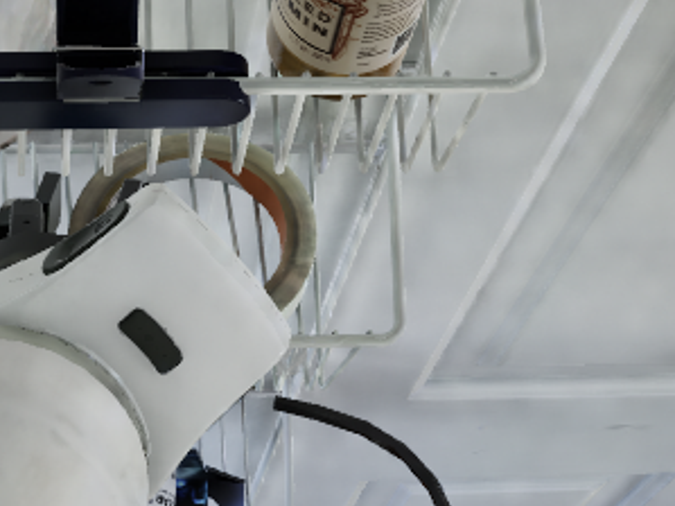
Question: The black clip at (102, 23) from the spot at (292, 190), distance?
Answer: 0.280 metres.

Question: Work out which of the black clip at (102, 23) and the spot at (292, 181) is closer to the camera.
Answer: The black clip at (102, 23).

Question: How far is the spot at (265, 486) from where the picture was taken?
Answer: 1.260 metres.

Question: What is the direct line distance between the spot at (28, 240) and the spot at (265, 486)?
Answer: 0.679 metres.

Question: What's the z-distance of the spot at (292, 190) from the camera?
Answer: 0.761 metres.

Question: camera to the spot at (28, 240) distance pls
Answer: 0.603 metres.

